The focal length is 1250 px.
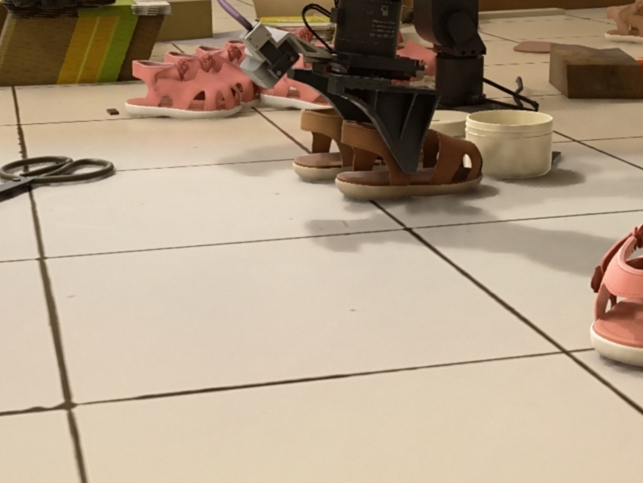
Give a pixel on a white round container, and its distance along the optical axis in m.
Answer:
(506, 134), 1.222 m

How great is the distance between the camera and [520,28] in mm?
2528

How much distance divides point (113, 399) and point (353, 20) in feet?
1.66

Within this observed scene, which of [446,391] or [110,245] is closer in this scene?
[446,391]

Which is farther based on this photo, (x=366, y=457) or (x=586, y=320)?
(x=586, y=320)

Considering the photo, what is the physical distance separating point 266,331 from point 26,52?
44.99 inches

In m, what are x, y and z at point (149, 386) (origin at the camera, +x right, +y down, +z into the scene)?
(-0.101, 0.084, 0.730)

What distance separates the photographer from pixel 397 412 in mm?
690

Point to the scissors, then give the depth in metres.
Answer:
(28, 177), 1.229 metres

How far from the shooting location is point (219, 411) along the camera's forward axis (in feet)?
2.27

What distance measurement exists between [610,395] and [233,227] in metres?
0.44

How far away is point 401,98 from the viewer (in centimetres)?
111.3

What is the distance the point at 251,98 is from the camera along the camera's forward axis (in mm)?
1643

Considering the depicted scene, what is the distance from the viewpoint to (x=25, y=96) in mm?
1759

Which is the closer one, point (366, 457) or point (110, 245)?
point (366, 457)

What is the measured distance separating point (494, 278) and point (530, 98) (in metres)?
0.82

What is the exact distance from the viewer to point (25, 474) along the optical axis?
0.62 metres

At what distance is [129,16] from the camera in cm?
185.4

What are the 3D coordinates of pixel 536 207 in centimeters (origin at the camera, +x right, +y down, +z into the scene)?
(19.3, -3.1, 112.7)
